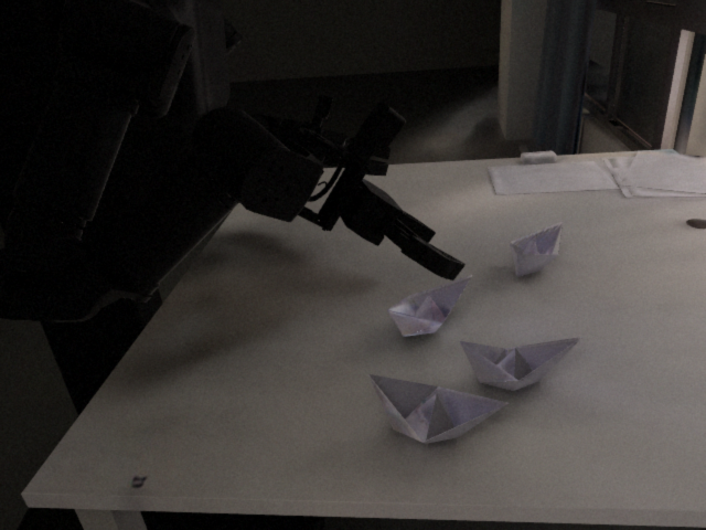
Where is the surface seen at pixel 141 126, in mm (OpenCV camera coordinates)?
(-308, -202, 813)

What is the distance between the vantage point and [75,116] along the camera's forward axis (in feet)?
2.00

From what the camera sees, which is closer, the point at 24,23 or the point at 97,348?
the point at 24,23

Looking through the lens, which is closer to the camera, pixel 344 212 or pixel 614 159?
pixel 344 212

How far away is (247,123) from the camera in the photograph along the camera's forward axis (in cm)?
59.9

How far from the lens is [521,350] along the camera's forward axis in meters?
0.79

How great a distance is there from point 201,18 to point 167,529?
91.6cm

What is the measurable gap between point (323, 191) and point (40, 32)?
1.577ft

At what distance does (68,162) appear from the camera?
0.61 meters

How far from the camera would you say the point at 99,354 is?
105.1 cm

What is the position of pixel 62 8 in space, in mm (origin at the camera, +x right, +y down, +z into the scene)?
(-329, -290, 630)

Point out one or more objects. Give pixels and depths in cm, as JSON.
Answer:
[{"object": "pale lavender paper boat", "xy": [500, 364], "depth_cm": 76.1}, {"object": "single white paper sheet", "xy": [567, 181], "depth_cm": 143.1}, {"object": "small white block", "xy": [552, 158], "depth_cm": 157.0}]

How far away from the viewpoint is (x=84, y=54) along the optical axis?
2.085 ft

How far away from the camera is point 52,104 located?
614 millimetres

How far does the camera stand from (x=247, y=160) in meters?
0.56

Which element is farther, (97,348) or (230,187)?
(97,348)

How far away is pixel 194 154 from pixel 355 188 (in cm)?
20.3

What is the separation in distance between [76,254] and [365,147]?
13.53 inches
